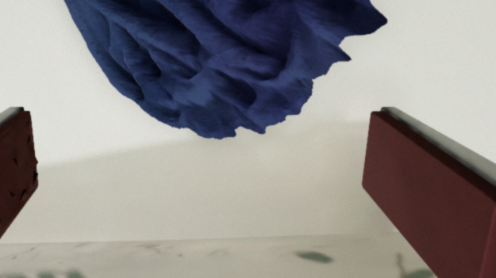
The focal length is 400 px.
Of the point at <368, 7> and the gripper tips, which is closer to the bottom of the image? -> the gripper tips
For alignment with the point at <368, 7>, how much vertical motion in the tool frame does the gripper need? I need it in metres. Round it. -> up: 0.03 m
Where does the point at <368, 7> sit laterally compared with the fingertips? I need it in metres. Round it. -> right: 0.10 m
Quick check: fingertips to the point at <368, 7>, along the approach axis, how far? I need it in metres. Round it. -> 0.13 m
